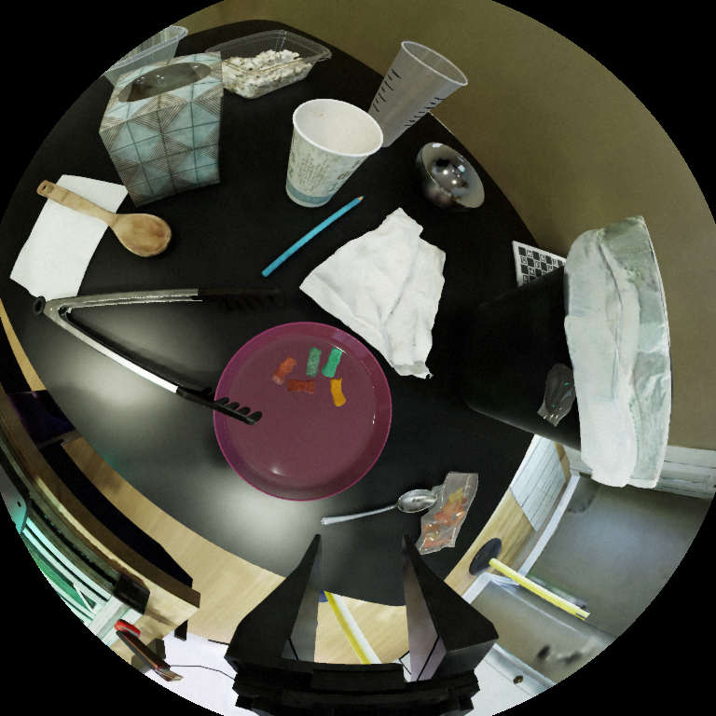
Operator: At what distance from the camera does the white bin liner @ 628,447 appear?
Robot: 4.5 inches
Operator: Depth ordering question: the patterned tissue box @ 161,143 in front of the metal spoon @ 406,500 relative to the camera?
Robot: yes
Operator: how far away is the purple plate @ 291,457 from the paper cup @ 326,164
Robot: 11.5 inches
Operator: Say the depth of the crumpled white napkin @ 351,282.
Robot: 11.5 inches
